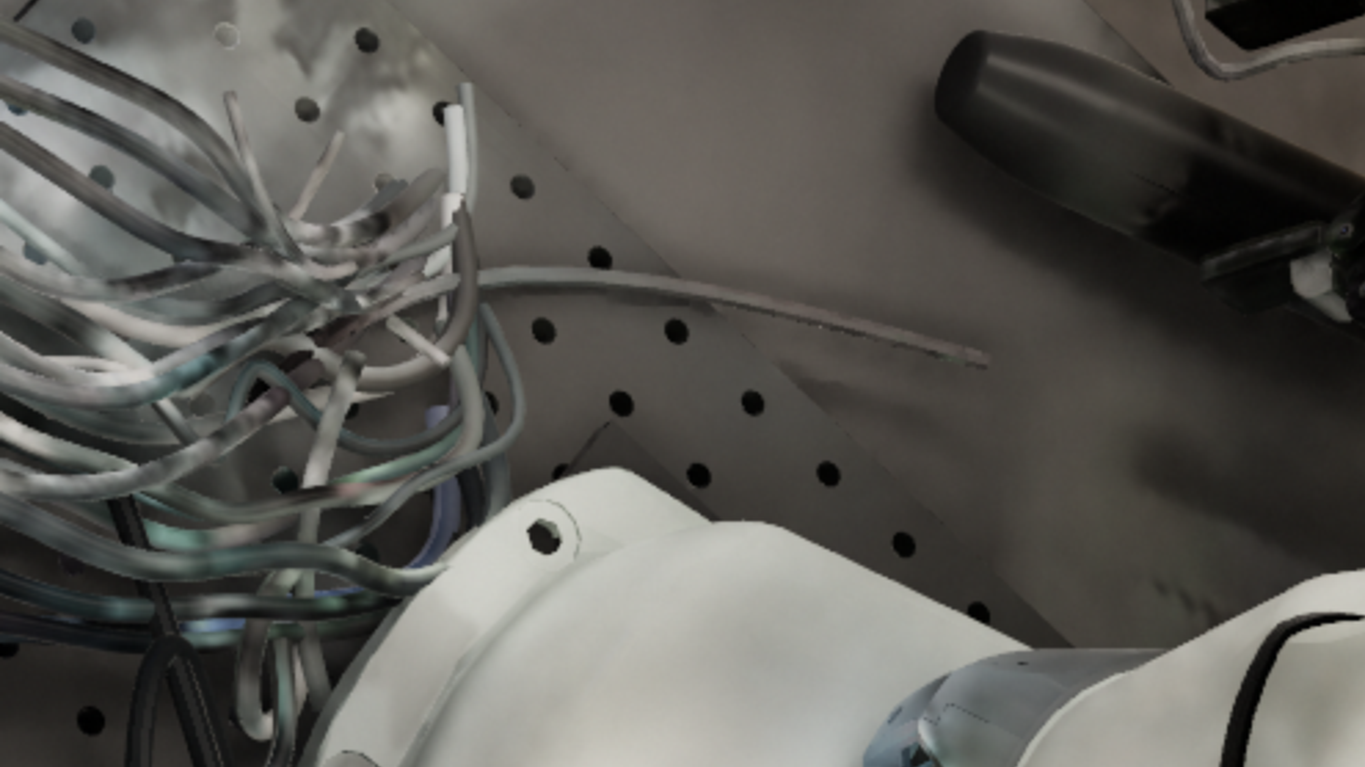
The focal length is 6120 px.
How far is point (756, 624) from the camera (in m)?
1.320
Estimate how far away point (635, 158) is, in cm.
149.1
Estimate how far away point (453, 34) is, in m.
1.474
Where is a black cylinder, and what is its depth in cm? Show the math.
Position in the image: (1109, 139)
Edge pixels: (1111, 227), (1175, 88)
Size in pixels = √((1175 - 1111)² + (227 - 88)²) = 153 px
Physical size ≈ 3.8 cm
Distance = focal length × physical size / size in pixels = 6120 × 3.8 / 153 = 152.0 cm
